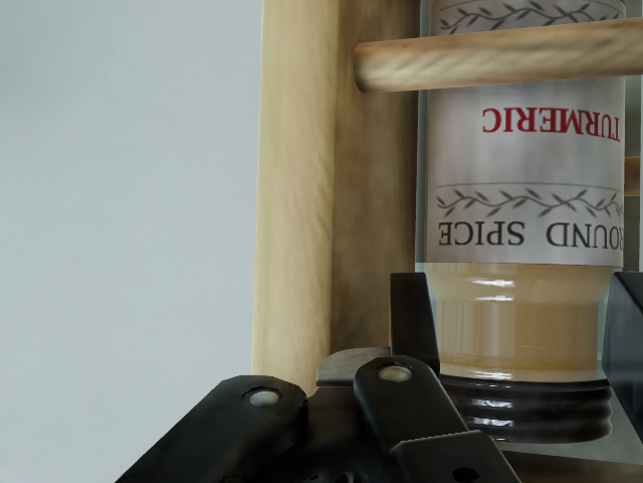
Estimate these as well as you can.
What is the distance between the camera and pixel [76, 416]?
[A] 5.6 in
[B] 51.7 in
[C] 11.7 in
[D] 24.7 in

[C]

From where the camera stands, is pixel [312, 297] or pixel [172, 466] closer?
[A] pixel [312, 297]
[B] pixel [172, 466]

[B]

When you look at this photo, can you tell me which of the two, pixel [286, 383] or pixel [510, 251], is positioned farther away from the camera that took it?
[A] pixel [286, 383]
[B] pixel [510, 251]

[B]

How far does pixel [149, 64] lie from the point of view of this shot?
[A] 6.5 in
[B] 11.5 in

[B]

